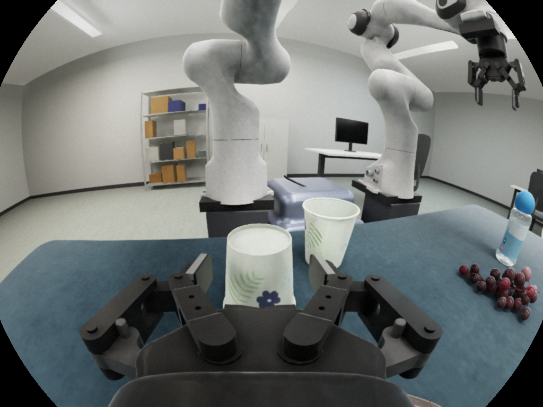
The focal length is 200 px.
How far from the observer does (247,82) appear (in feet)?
1.371

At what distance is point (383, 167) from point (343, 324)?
512mm

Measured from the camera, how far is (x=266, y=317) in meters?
0.072

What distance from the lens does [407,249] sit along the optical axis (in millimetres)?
293

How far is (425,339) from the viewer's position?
0.150ft

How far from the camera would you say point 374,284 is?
91 millimetres

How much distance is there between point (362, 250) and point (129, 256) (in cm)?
36.8

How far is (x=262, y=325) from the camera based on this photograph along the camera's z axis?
67mm

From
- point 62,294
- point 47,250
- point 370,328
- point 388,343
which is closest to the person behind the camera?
point 388,343

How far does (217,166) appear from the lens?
1.427 ft

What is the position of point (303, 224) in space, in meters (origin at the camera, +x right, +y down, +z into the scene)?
(0.081, 0.054, 0.505)

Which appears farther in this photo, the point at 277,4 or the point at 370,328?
the point at 277,4

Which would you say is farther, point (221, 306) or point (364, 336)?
point (221, 306)

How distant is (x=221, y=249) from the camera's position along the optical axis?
0.984 feet

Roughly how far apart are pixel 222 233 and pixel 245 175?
14.3 centimetres

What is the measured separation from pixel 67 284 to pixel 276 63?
55.4cm

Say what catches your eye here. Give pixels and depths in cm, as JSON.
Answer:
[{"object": "paper cup", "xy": [331, 221], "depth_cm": 22.2}, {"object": "blue capped bottle", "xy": [496, 253], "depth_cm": 22.2}]

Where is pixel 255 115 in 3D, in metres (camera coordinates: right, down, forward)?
(-0.034, -0.193, 0.417)
